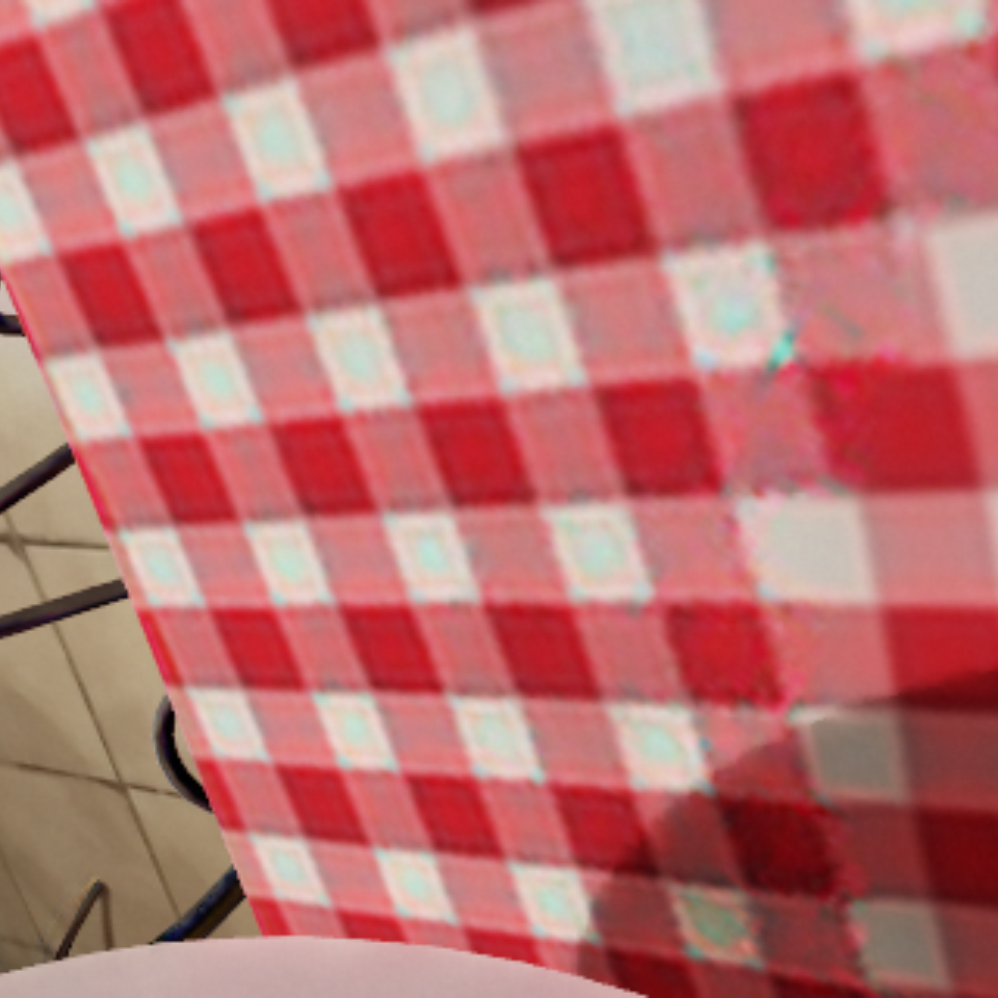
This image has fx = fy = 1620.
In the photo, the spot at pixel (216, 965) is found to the left of the gripper.
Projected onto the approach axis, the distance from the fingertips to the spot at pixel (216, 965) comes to 2.3 cm.
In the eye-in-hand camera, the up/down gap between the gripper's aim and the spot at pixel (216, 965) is 2.3 cm down.
